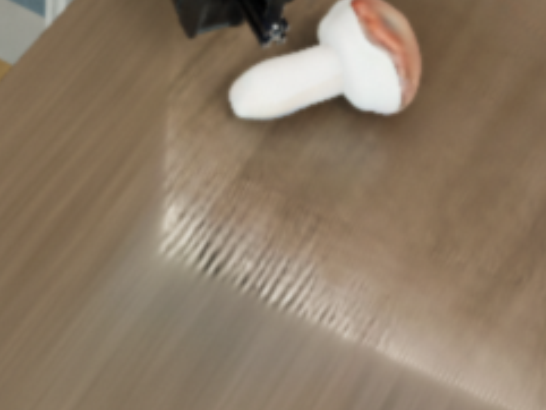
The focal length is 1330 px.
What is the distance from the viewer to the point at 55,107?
21.51 inches

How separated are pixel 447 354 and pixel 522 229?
7.0 cm

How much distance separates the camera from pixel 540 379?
51.3 centimetres

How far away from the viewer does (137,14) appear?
1.909ft

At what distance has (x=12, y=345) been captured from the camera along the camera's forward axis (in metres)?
0.483

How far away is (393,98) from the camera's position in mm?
549

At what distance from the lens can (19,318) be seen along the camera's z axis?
0.490 meters

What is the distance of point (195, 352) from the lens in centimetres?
49.5

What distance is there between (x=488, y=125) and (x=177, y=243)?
0.495 feet

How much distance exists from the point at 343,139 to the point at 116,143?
96mm

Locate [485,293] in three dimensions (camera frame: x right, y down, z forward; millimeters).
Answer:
(83, 34, 531)

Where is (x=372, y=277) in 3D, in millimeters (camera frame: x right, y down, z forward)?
(39, 28, 526)

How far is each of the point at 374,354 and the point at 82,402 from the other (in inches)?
4.41

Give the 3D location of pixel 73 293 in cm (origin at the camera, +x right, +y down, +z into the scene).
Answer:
(-7.5, 3.3, 50.0)

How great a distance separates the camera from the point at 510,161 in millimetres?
570

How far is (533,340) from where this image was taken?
522 millimetres
